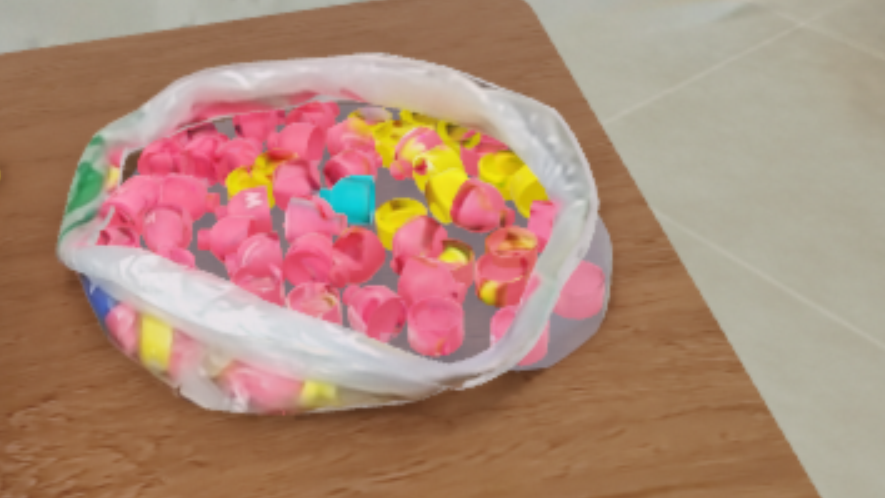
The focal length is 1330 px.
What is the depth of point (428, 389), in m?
0.622
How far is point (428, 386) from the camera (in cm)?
62.1
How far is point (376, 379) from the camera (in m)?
0.624
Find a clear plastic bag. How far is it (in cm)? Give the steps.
Position in the image: (186, 321)
Edges: (57, 256), (597, 211)
Apparent size = sqrt((597 - 57)^2 + (256 - 211)^2) = 542 px
True size: about 28.7 cm
Distance = focal length * true size / apparent size = 1330 * 28.7 / 542 = 70.4 cm
